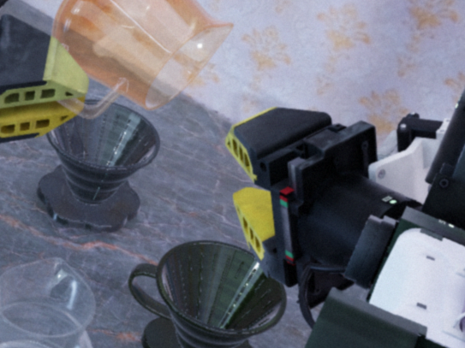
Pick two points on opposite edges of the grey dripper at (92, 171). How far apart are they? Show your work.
Physical span ≈ 12.6 cm
Opposite edges: (74, 228), (115, 102)
Span in pixels = √((115 − 74)² + (228 − 102)²) = 133 px
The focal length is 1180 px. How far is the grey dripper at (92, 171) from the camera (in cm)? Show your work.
Depth = focal length × physical span ÷ span in pixels = 1180 × 12.6 ÷ 133 = 111.8 cm
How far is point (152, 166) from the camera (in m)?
1.188
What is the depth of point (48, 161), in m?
1.161
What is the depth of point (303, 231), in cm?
68.8
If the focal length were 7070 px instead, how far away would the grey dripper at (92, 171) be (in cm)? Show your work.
Depth = focal length × physical span ÷ span in pixels = 7070 × 12.6 ÷ 133 = 669.8 cm
